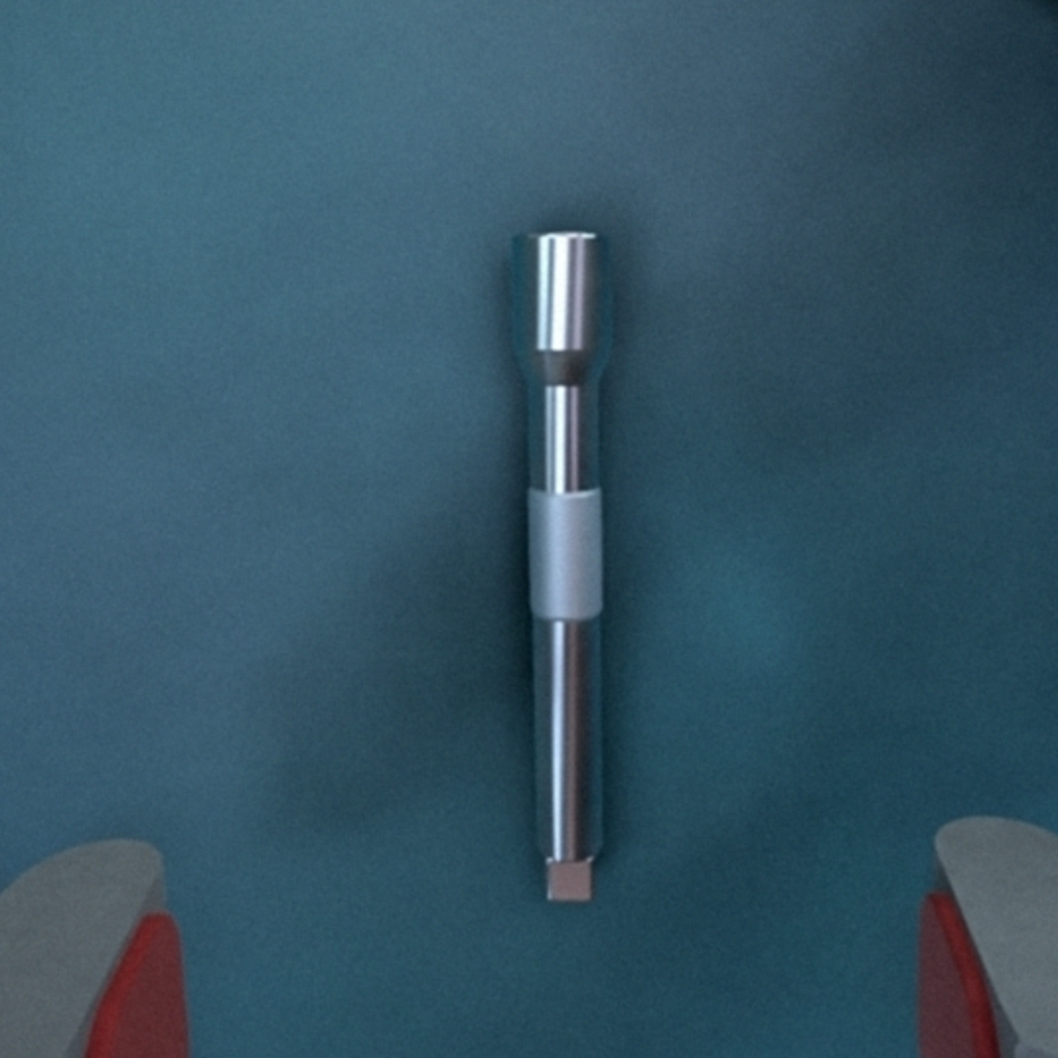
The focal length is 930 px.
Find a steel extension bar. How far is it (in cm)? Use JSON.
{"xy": [553, 281], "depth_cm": 15.5}
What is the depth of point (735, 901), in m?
0.188
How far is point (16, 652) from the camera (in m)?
0.179
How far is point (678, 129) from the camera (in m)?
0.166
